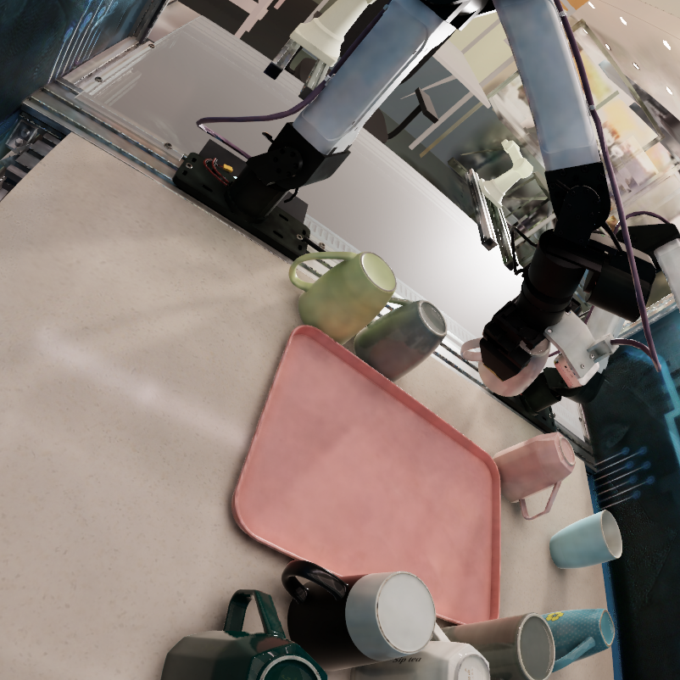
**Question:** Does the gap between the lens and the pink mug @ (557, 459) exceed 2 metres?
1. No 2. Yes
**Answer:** 1

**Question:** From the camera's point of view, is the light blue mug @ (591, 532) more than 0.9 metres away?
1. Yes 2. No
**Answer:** 2

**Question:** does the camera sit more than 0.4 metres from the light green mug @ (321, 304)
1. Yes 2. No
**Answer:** 1

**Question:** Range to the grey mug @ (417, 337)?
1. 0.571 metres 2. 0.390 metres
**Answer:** 1

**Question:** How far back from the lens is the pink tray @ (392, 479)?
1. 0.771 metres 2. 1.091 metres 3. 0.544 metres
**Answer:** 3

